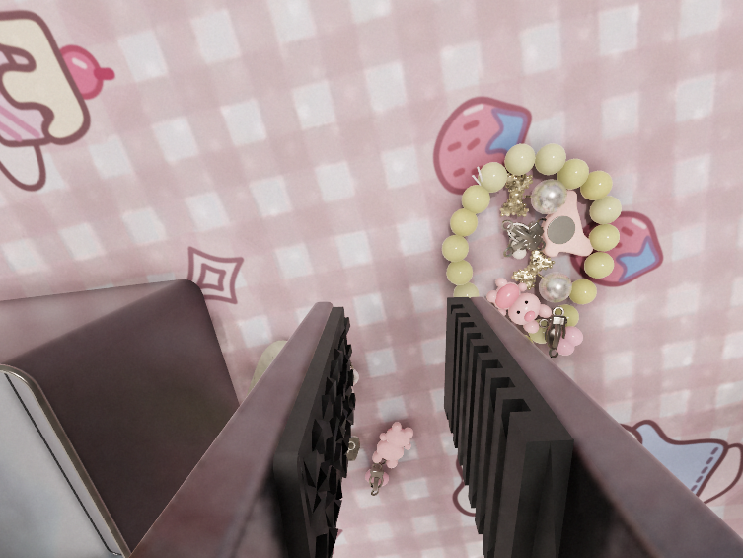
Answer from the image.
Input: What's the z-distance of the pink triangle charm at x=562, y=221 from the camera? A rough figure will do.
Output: 5 in
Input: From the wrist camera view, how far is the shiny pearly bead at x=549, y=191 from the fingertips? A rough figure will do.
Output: 3 in
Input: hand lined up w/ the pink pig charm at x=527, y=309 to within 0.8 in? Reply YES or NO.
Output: NO
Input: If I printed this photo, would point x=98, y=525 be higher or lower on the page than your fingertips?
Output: lower
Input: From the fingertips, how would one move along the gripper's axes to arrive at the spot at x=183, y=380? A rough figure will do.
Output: 3 in left, 1 in down and 2 in forward
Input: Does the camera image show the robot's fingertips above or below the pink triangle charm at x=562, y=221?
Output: below
